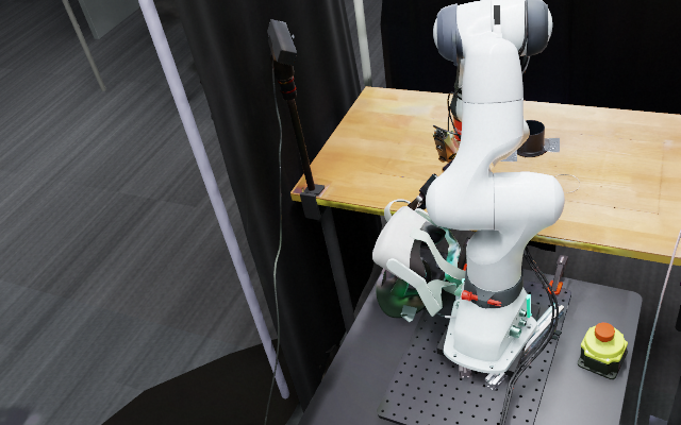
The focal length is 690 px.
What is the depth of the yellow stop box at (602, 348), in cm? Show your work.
Physical size ≈ 8.9 cm
Opposite edges: (583, 340), (624, 359)
Apparent size = sqrt((624 - 583)^2 + (359 - 340)^2) = 45 px
Distance = focal length * physical size / apparent size = 690 * 8.9 / 45 = 136.5 cm
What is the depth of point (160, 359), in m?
2.753
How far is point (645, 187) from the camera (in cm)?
182.0
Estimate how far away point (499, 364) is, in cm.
142.6
